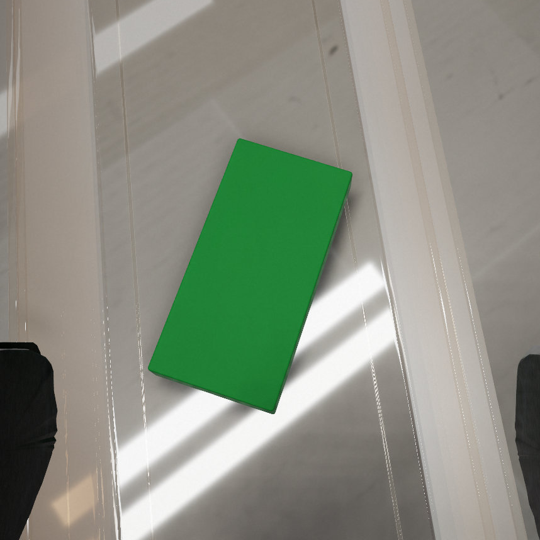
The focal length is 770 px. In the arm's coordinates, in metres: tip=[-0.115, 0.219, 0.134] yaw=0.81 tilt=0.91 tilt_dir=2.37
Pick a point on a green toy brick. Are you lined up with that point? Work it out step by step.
Green toy brick: at (253, 294)
Where the gripper would land if lowered straight down: (290, 416)
Gap right in the picture ≈ -0.009 m
Gap up in the picture ≈ 0.029 m
Picture right, in the arm's axes = (cos(yaw), sin(yaw)) = (cos(0.81), sin(0.81)) = (0.689, 0.724)
Picture up, in the arm's axes = (-sin(yaw), cos(yaw)) = (-0.724, 0.689)
Move = gap right · picture right + gap up · picture up = -0.009 · (0.689, 0.724) + 0.029 · (-0.724, 0.689) = (-0.027, 0.013) m
New position = tip + move = (-0.115, 0.219) + (-0.027, 0.013) = (-0.142, 0.232) m
Length of the move = √((-0.027)² + 0.013²) = 0.030 m
Lined up (within 0.02 m)? 0.030 ≥ 0.02, so no
